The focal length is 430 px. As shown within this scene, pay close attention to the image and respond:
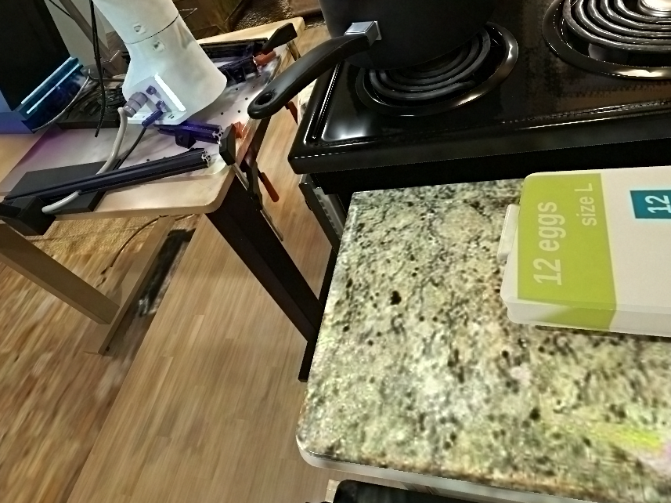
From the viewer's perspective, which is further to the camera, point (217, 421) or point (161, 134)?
point (217, 421)

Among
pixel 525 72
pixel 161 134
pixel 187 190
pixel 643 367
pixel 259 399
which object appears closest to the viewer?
pixel 643 367

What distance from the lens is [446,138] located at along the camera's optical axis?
0.41m

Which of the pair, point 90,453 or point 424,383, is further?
point 90,453

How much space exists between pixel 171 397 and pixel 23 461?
0.58 metres

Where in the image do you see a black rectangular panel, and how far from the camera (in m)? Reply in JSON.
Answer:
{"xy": [16, 34], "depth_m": 1.087}

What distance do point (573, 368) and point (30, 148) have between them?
1.25 meters

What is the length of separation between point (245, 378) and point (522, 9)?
124.7 centimetres

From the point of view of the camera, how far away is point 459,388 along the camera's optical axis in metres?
0.33

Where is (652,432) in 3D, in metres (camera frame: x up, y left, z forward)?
(-0.119, -0.207, 0.274)

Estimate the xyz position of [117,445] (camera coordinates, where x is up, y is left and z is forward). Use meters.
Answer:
(-0.634, 0.710, 1.408)

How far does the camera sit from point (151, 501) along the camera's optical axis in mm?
1257

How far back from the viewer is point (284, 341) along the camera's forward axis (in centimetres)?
143.6

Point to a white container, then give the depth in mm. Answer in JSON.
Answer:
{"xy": [612, 229], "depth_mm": 300}

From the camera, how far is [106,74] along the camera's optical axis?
1170 mm

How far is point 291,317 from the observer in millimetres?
1187

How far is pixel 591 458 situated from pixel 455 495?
388 millimetres

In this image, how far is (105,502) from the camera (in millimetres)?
1303

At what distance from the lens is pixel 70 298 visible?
1498 mm
